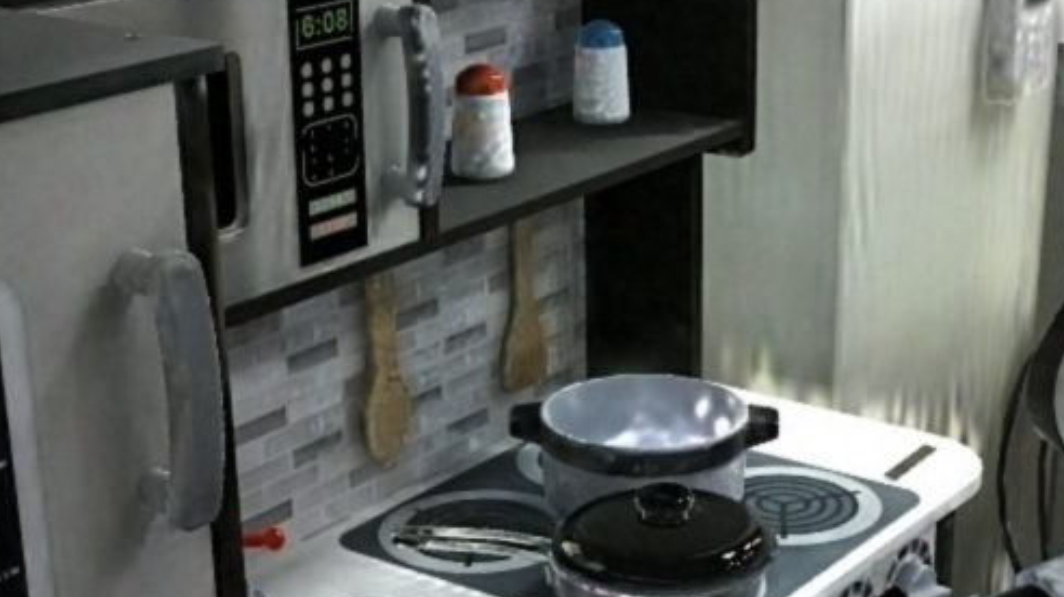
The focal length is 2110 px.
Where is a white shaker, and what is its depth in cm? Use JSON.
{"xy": [606, 74], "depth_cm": 127.8}
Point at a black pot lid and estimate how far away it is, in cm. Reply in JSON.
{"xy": [658, 522], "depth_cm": 111.9}
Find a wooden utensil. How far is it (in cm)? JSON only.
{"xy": [388, 442], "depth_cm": 125.8}
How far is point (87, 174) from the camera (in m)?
0.68
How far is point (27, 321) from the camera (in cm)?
67.4
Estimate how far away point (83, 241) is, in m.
0.69
